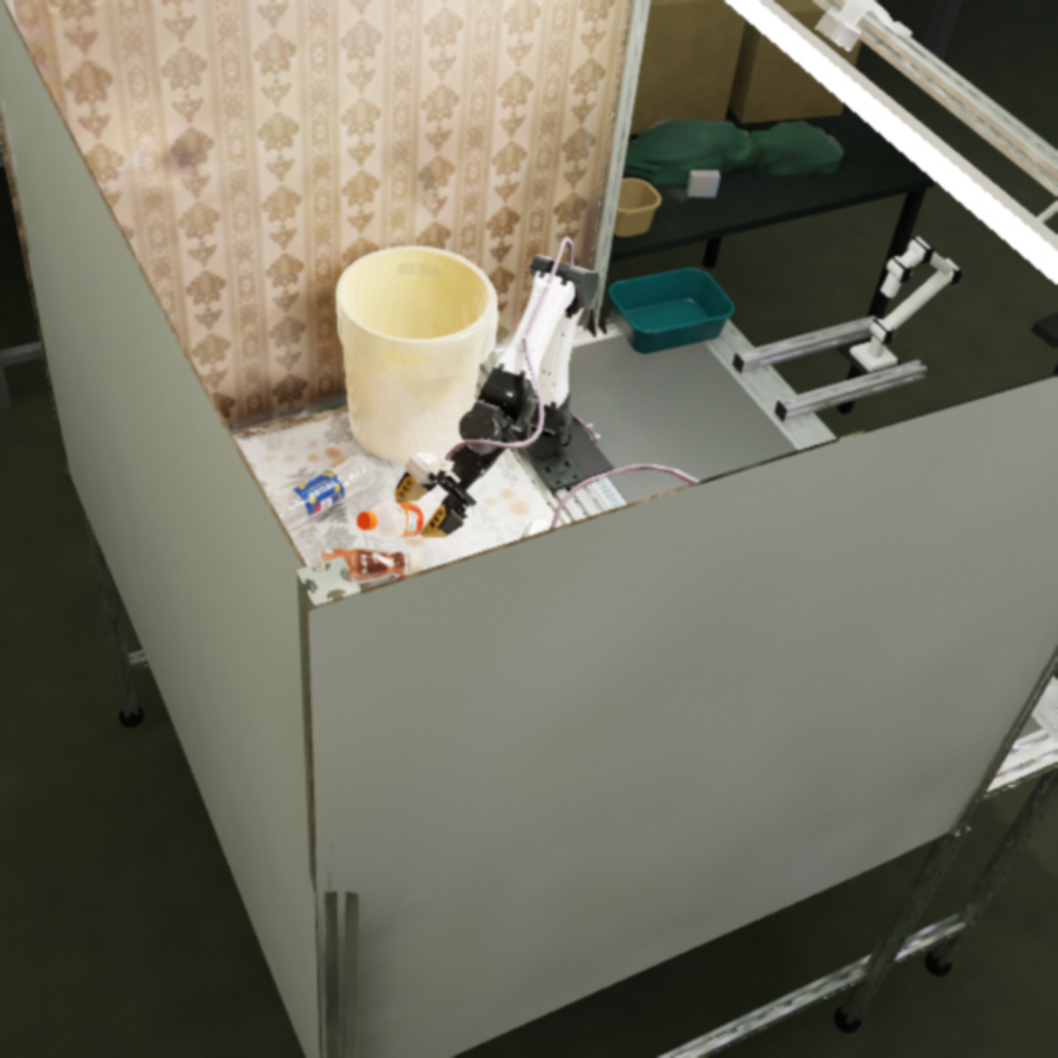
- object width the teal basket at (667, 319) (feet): 0.8
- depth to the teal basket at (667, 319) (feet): 9.6
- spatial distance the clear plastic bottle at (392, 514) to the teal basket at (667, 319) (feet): 3.3
